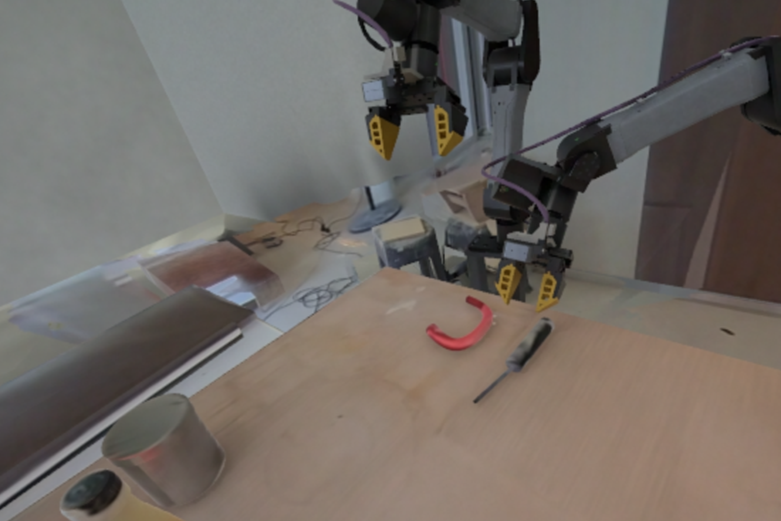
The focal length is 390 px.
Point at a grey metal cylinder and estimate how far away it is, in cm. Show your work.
Position in the image: (171, 469)
Edge pixels: (129, 411), (207, 489)
Size in pixels = sqrt((207 - 129)**2 + (489 - 411)**2) = 110 px
Real size ~ 14.5 cm
Distance from the camera = focal length * real size / size in pixels = 390 * 14.5 / 110 = 51.4 cm
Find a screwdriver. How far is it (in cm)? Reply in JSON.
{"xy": [514, 364], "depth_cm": 57.6}
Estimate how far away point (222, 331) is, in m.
0.851
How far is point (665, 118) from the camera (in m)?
0.508
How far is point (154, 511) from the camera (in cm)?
32.6
